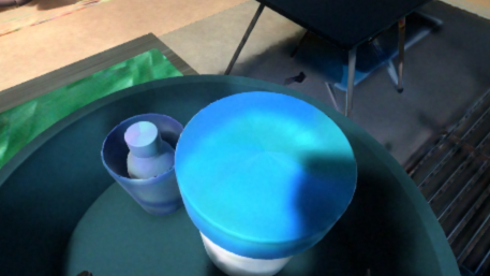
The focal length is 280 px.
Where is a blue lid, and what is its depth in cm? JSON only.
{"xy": [254, 199], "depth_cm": 11.6}
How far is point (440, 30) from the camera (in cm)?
155.2
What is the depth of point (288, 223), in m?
0.110
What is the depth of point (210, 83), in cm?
22.2
